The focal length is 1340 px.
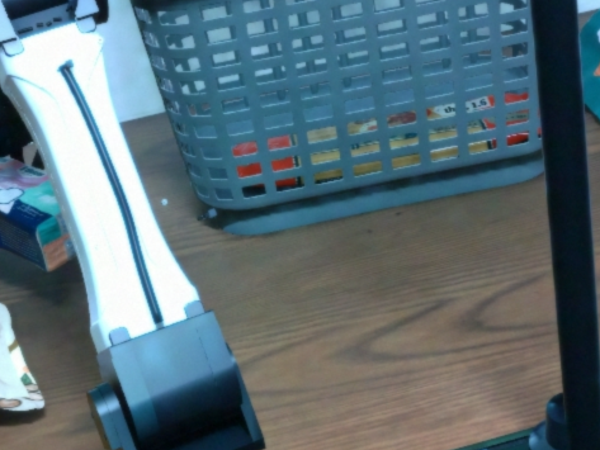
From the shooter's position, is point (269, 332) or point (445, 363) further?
point (269, 332)

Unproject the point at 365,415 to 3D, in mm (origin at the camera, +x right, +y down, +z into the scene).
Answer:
(49, 140, 988)

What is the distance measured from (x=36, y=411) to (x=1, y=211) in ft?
0.610

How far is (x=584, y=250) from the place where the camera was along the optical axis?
77.9cm

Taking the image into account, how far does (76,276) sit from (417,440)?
0.421m

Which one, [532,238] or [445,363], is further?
[532,238]

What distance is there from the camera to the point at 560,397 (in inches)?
34.82

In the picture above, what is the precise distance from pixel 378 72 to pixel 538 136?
0.205 m

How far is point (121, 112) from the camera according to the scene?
1.535 meters

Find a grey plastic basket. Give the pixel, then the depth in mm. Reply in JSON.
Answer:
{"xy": [215, 175], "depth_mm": 1318}

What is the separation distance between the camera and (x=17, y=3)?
81.2 cm

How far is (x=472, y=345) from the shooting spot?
1045 mm

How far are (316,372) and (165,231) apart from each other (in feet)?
0.995

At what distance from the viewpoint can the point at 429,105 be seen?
1.192 m

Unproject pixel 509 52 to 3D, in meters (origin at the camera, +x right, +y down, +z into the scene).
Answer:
(0.243, -0.200, 1.547)

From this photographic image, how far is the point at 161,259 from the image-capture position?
80.8 cm

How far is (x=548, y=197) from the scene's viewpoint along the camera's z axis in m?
0.768

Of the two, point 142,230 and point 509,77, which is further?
point 509,77
